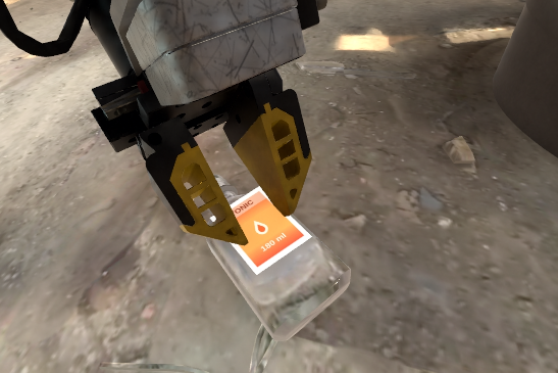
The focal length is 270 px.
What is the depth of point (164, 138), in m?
0.120
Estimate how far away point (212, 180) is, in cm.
13.2
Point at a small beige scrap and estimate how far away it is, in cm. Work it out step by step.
Location: (461, 155)
Edges: (451, 140), (465, 163)
Apparent span = √((465 - 451)² + (163 - 140)²) = 27 px
True span ≈ 2.3 cm
Depth = focal length × true span / apparent span = 270 × 2.3 / 27 = 23.0 cm
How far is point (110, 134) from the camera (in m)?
0.134
